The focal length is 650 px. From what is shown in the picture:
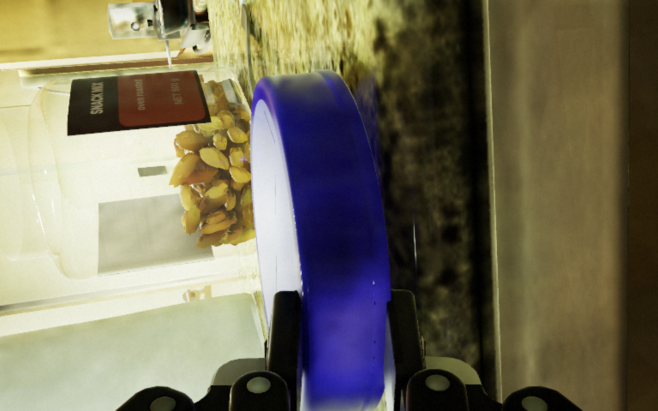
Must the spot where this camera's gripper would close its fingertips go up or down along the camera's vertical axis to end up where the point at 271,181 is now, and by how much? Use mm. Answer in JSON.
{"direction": "up", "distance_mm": 39}

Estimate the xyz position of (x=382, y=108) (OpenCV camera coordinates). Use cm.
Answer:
(1.6, -2.9, 19.4)

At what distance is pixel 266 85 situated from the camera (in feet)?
0.636

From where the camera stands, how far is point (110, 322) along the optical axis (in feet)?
1.805

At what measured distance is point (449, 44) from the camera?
186 mm

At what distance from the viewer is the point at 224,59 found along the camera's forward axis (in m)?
0.561

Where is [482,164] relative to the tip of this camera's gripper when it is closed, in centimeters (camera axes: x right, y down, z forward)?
(4.3, -4.4, 1.9)

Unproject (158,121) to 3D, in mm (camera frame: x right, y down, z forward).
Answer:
(-108, -53, 410)

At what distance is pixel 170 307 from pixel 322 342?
42.6 cm

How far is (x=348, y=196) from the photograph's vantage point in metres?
0.166

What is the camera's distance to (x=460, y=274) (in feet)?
0.654

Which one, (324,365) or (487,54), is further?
(487,54)

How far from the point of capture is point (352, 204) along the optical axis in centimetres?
16.5

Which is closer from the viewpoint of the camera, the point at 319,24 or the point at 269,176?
the point at 269,176

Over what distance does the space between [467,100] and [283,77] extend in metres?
0.056

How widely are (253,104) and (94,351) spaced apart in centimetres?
36.5

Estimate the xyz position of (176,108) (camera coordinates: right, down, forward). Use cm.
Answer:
(-10.0, -6.3, 42.3)

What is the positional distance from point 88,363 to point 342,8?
39.9 centimetres

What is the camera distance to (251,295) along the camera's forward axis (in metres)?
0.581

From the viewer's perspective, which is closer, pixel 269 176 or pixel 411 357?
pixel 411 357

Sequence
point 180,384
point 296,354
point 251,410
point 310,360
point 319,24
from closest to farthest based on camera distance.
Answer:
point 251,410
point 296,354
point 310,360
point 319,24
point 180,384

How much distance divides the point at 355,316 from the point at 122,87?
0.336 metres

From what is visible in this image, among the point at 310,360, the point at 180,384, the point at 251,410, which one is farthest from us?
the point at 180,384

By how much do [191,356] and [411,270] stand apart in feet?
1.190

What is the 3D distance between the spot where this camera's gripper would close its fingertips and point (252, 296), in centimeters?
41.8

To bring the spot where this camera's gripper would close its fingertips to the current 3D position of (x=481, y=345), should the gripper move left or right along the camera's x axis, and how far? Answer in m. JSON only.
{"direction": "right", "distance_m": 0.045}

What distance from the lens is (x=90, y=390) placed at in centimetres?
49.4
